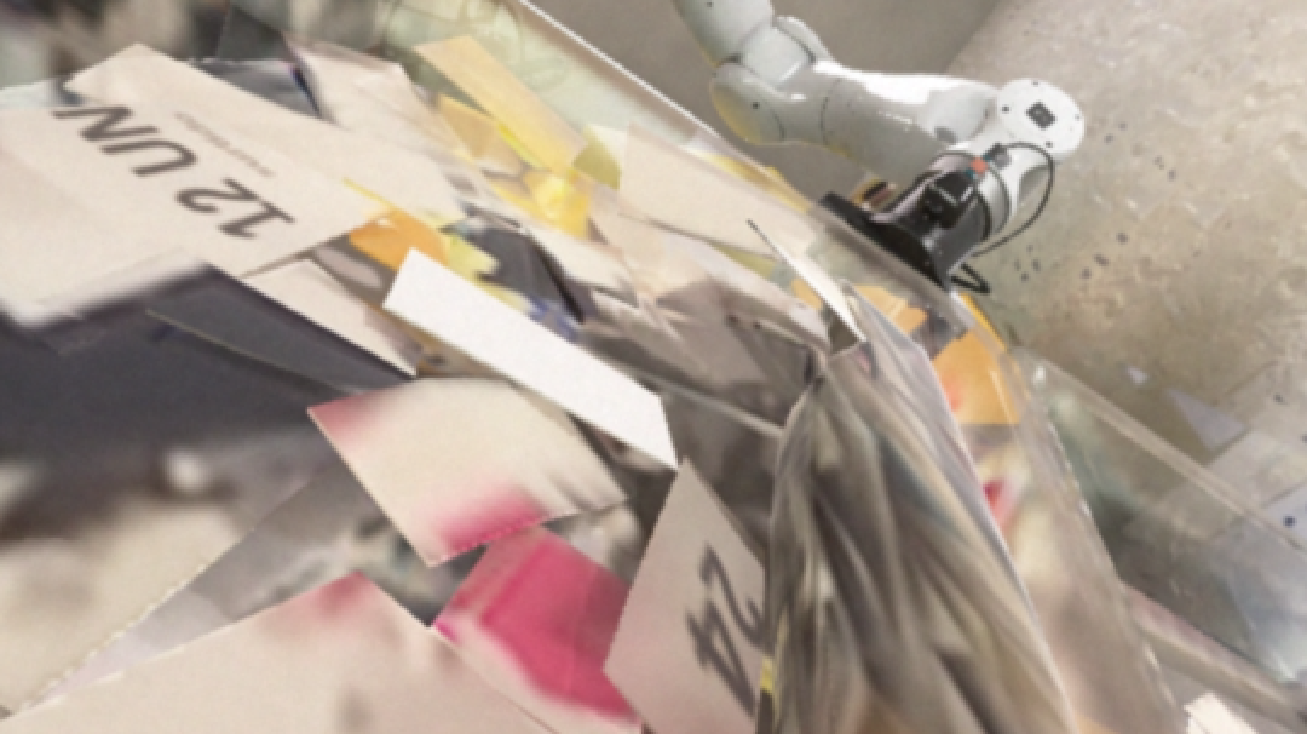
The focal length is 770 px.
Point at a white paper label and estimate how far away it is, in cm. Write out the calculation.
Pixel: (594, 383)
Endpoints: (397, 277), (672, 444)
Apparent span = sqrt((672 - 397)^2 + (444 - 277)^2) = 322 px
Physical span ≈ 4.6 cm
Depth = focal length * physical span / apparent span = 770 * 4.6 / 322 = 11.0 cm
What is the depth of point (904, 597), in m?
0.098
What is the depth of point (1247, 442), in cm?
84.7
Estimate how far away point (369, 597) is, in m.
0.064
